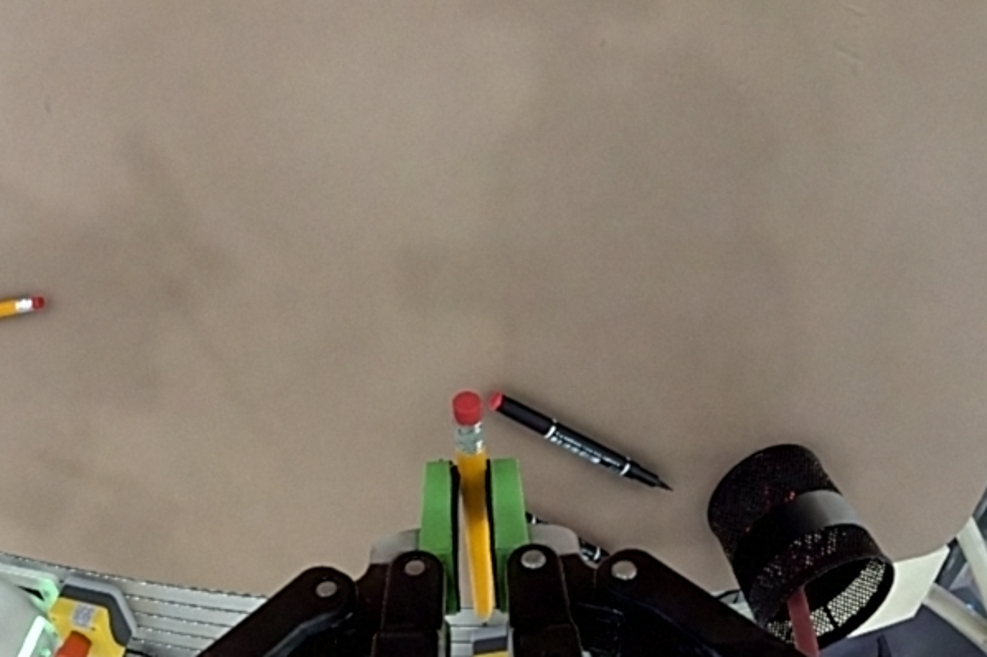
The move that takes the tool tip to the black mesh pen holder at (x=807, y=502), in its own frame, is 18 cm to the right, 8 cm down and 9 cm forward.
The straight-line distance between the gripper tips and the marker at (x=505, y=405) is 13 cm.
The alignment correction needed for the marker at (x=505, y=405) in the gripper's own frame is 2 cm to the right and 4 cm down.
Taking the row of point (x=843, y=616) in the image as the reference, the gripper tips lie above it.
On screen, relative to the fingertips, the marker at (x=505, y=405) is higher.
